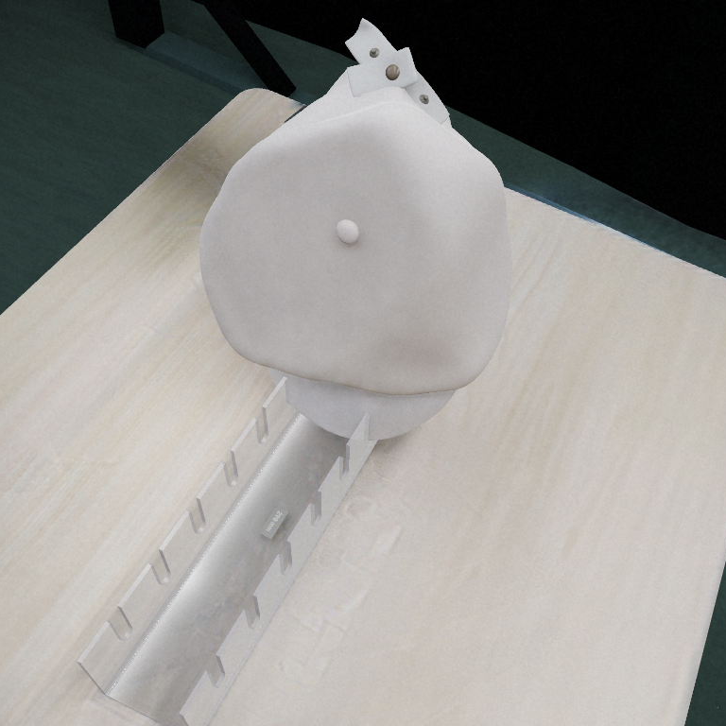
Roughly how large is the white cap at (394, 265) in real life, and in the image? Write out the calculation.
Physical size: about 19.4 cm
Endpoints: (255, 144), (494, 352)
Size in the image = sqrt((494 - 255)^2 + (352 - 144)^2) = 317 px
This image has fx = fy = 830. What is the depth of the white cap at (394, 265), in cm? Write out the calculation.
Distance = focal length * physical size / size in the image = 830 * 19.4 / 317 = 50.8 cm
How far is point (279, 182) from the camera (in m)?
0.484
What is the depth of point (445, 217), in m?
0.464
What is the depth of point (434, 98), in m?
0.525
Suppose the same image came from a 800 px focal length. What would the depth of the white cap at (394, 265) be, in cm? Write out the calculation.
Distance = focal length * physical size / size in the image = 800 * 19.4 / 317 = 49.0 cm
